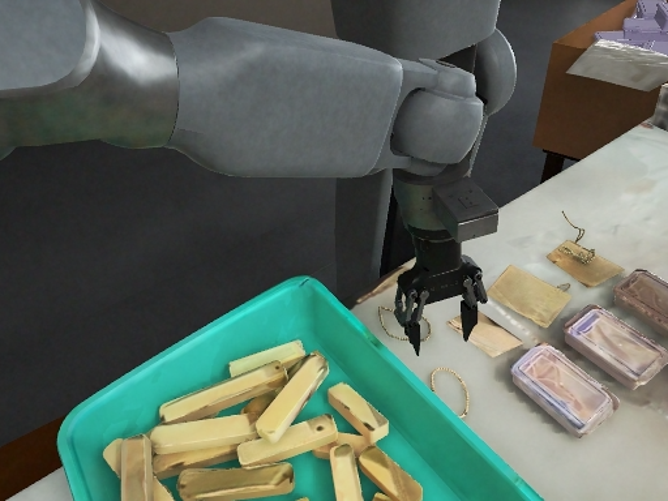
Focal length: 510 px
(1) the wooden block at <227, 392> how wide
Give it in cm.
Solution: 3.3 cm.
(2) closer to camera: the beige pouch at <527, 302> or the beige block at <268, 431>?
Solution: The beige block.
(3) What's the grasp width for the beige block at <268, 431>? Give it in cm.
Solution: 3.2 cm.
(4) which of the box at <634, 29> and the wooden block at <227, 392> does the camera see from farther away
Solution: The box.
(5) How long does the wooden block at <227, 392> measure from end to end? Give it in cm.
Solution: 16.0 cm.
